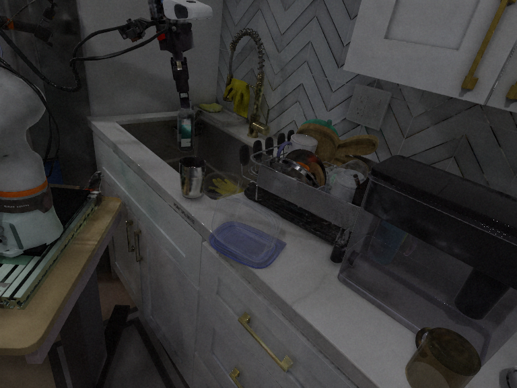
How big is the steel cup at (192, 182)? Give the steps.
True span ≈ 11.6 cm
Edge pixels: (192, 156), (192, 199)
Apparent span = 199 − 156 = 43 px
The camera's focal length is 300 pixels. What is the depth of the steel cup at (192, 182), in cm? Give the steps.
Distance from the camera = focal length × true span / apparent span = 300 × 11.6 / 43 = 80.9 cm
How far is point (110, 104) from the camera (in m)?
1.261
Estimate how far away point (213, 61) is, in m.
1.494
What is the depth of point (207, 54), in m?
1.453
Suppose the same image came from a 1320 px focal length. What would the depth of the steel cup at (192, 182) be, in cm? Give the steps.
Distance from the camera = focal length × true span / apparent span = 1320 × 11.6 / 43 = 356.1 cm
